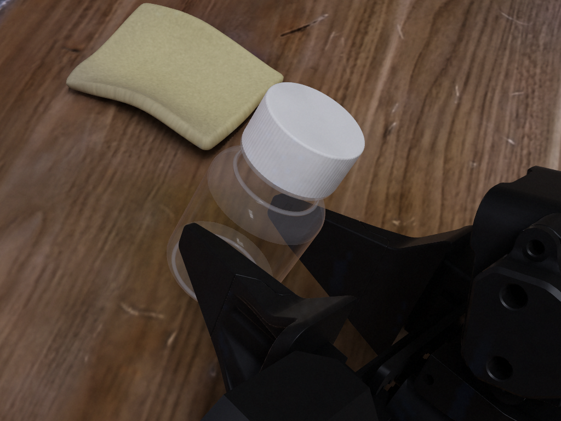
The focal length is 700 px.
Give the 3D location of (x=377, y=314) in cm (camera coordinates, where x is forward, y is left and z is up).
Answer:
(26.8, -3.7, -4.0)

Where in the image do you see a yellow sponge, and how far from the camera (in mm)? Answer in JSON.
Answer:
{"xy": [175, 60], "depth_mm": 418}

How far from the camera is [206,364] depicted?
0.320 meters

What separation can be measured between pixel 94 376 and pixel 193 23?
216 millimetres

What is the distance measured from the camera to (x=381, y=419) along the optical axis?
0.649 feet

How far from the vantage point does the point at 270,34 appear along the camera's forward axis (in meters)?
0.449

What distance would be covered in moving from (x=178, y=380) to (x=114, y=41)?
0.213 m

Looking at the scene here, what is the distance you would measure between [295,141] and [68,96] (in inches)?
9.41

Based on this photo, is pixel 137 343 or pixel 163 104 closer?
pixel 137 343

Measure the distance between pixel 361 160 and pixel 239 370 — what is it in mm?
198

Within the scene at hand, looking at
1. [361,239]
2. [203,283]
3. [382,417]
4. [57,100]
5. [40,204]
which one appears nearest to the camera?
[382,417]

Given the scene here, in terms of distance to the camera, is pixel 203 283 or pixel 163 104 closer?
pixel 203 283

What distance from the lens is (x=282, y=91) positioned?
0.231 m

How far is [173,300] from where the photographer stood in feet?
1.107

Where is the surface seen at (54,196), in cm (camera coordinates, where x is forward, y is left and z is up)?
(36.9, 11.9, 0.7)

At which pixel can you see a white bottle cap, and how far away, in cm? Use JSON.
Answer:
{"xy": [322, 153], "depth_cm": 21.6}

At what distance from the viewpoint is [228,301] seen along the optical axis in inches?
8.77

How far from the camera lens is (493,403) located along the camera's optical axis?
17.8cm

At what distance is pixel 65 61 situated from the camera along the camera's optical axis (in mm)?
428
